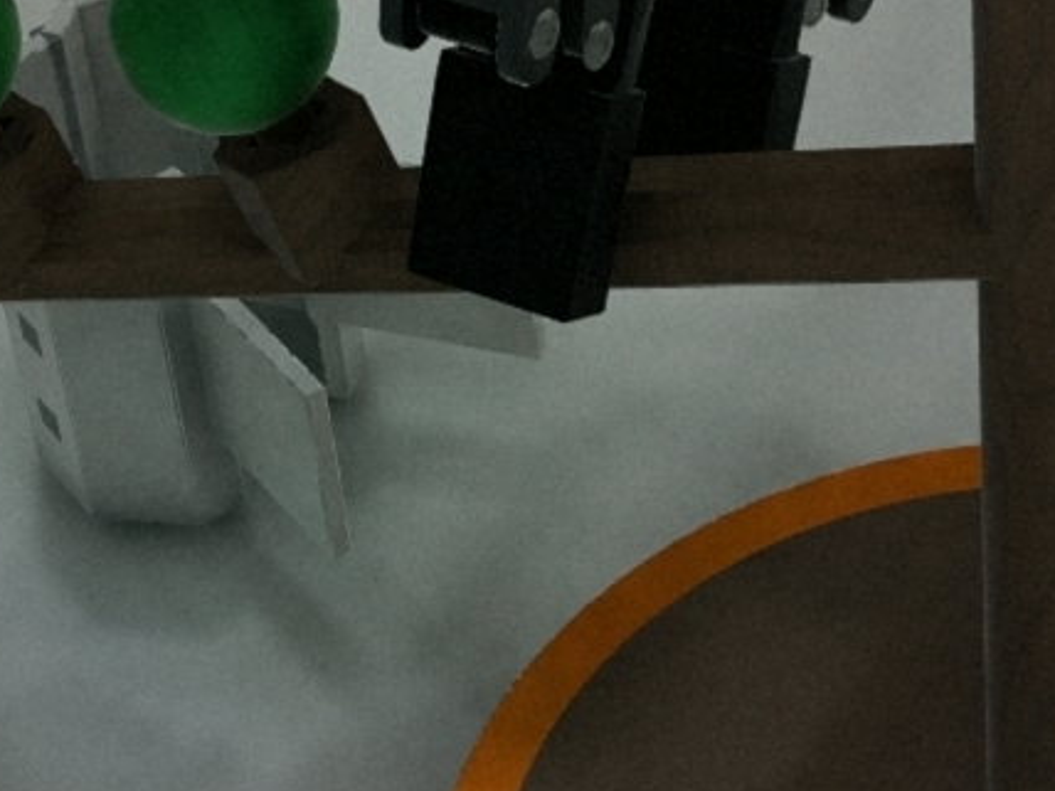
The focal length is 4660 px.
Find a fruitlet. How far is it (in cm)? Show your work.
Location: (213, 8)
Endpoints: (110, 40), (337, 40)
Span in the image = 337 − 110 = 227 px
Physical span ≈ 2.1 cm
Depth = focal length × physical span / span in the image = 4660 × 2.1 / 227 = 43.1 cm
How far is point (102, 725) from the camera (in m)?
0.564
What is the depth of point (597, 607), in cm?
51.9
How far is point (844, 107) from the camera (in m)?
0.624
